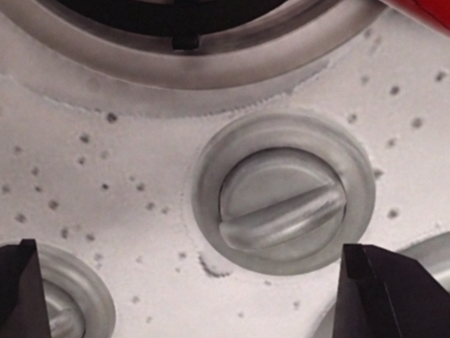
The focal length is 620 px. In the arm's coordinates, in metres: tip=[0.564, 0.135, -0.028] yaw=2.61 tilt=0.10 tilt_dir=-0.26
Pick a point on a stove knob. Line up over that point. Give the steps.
Stove knob: pixel (296, 204)
Spot straight below the gripper: (224, 139)
Error right in the picture: about 0.021 m
Error up in the picture: about -0.013 m
Picture right, in the arm's axes = (cos(yaw), sin(yaw)) = (cos(2.61), sin(2.61)) = (-0.862, 0.507)
Picture up, in the arm's axes = (-sin(yaw), cos(yaw)) = (-0.507, -0.862)
Move = error right * picture right + error up * picture up = 0.021 * (-0.862, 0.507) + (-0.013) * (-0.507, -0.862) = (-0.012, 0.022) m
New position = tip + move = (0.564, 0.135) + (-0.012, 0.022) = (0.552, 0.157) m
Length of the move = sqrt((-0.012)^2 + 0.022^2) = 0.025 m
Lined up to begin with (within 0.02 m)? 0.025 >= 0.02, so no
